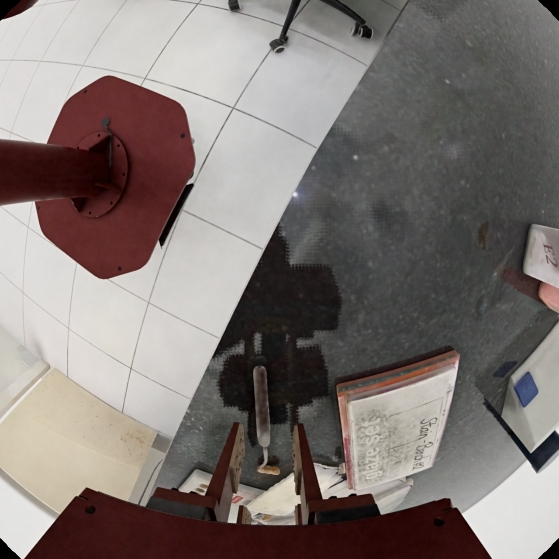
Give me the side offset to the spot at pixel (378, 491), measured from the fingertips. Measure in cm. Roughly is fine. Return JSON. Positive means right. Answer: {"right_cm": 11}
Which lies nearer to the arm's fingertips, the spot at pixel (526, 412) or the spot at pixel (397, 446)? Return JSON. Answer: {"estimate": "spot at pixel (397, 446)"}
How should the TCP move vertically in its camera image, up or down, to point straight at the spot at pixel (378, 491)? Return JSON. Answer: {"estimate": "down"}
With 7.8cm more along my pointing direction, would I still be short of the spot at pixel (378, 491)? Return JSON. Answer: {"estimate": false}
